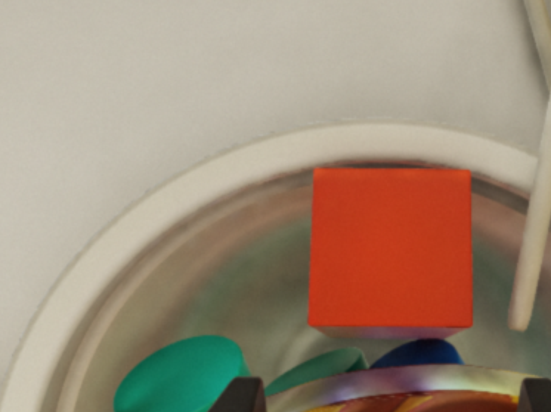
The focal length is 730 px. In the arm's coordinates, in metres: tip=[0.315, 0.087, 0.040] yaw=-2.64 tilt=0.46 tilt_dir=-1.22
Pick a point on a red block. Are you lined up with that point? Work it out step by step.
Red block: at (384, 219)
Where the gripper would land: (376, 330)
Offset right in the image ≈ 0.001 m
Offset up in the image ≈ 0.023 m
Image right, in the arm's axes = (cos(yaw), sin(yaw)) = (cos(-2.64), sin(-2.64)) = (-0.877, -0.481)
Image up, in the arm's axes = (-sin(yaw), cos(yaw)) = (0.481, -0.877)
Move = offset right · image right + offset up · image up = 0.001 · (-0.877, -0.481) + 0.023 · (0.481, -0.877) = (0.010, -0.021) m
Goal = tip + move = (0.315, 0.087) + (0.010, -0.021) = (0.325, 0.066) m
Length of the move = √(0.010² + (-0.021)²) = 0.023 m
Lined up (within 0.02 m)? 0.023 ≥ 0.02, so no
